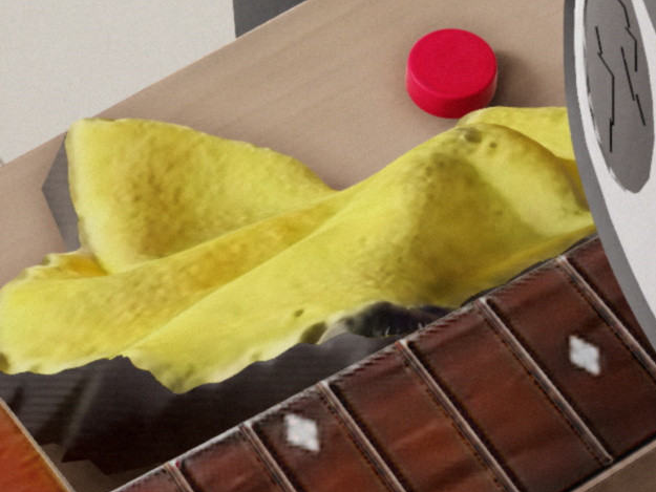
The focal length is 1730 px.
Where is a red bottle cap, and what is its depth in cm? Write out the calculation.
Location: (441, 89)
Edges: (406, 73), (497, 73)
Span in pixels = 497 - 406 = 91 px
Actual span ≈ 2.9 cm
Depth = focal length × actual span / span in pixels = 1730 × 2.9 / 91 = 55.1 cm
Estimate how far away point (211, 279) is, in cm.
45.6
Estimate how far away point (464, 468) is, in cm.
36.7
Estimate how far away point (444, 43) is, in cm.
55.9
